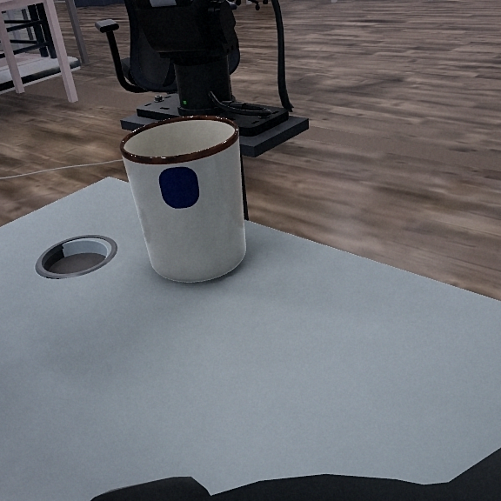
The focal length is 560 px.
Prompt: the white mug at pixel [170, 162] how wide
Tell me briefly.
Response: Width-wise, the white mug at pixel [170, 162] comes in at 2.8 inches.

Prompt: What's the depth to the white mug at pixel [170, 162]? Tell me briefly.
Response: The white mug at pixel [170, 162] appears at a camera distance of 12.9 inches.

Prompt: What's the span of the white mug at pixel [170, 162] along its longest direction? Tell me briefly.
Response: The physical length of the white mug at pixel [170, 162] comes to roughly 4.6 inches.

